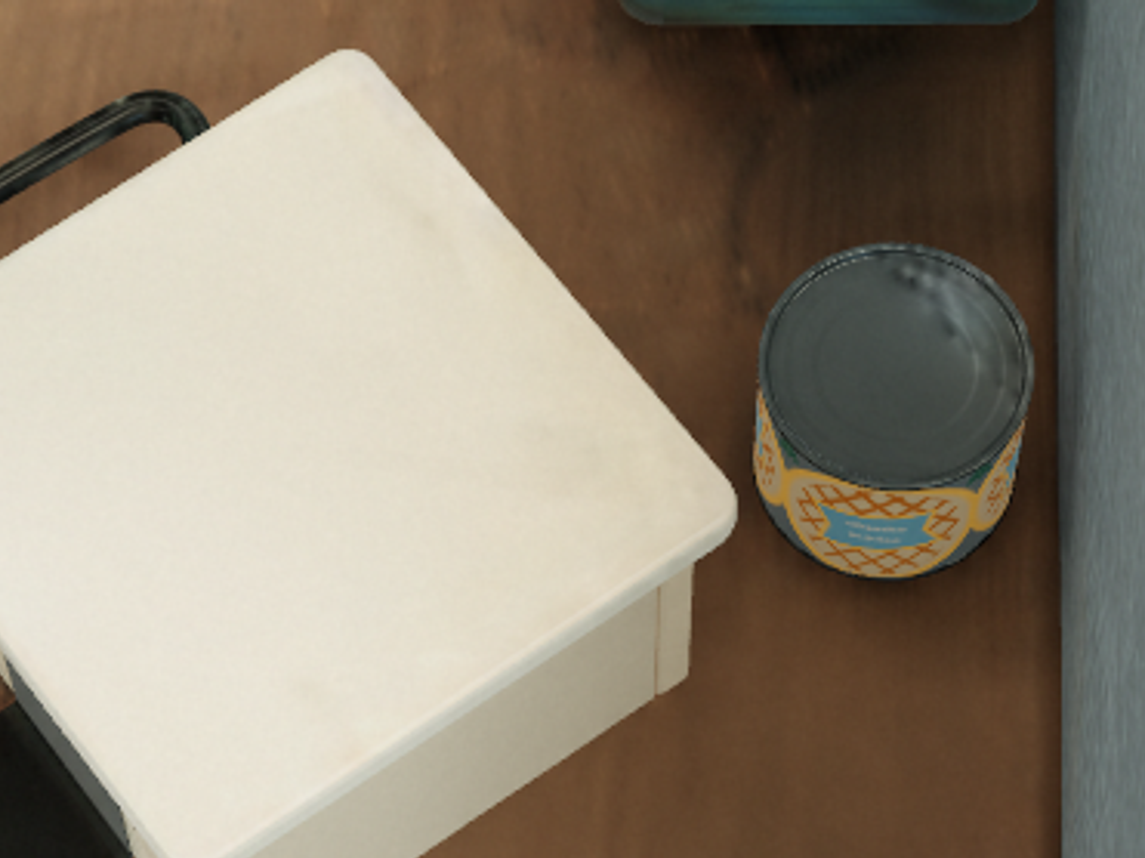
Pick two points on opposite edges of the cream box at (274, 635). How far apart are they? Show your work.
Actual span ≈ 16.7 cm
Edge pixels: (16, 250), (420, 854)
Apparent span = √((420 − 16)² + (854 − 250)²) = 727 px
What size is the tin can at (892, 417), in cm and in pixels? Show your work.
Actual span ≈ 8.2 cm
Edge pixels: (885, 582), (901, 244)
Apparent span = √((901 − 885)² + (582 − 244)²) = 338 px
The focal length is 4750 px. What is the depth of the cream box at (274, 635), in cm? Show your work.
Distance from the camera = focal length × actual span / apparent span = 4750 × 16.7 / 727 = 109.1 cm
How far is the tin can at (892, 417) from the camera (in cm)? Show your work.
Distance from the camera = focal length × actual span / apparent span = 4750 × 8.2 / 338 = 115.2 cm
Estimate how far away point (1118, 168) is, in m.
1.031
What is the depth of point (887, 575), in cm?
114.2
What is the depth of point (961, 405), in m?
1.107
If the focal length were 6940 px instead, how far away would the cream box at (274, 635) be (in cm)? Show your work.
Distance from the camera = focal length × actual span / apparent span = 6940 × 16.7 / 727 = 159.4 cm
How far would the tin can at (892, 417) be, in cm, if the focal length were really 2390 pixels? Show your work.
Distance from the camera = focal length × actual span / apparent span = 2390 × 8.2 / 338 = 58.0 cm
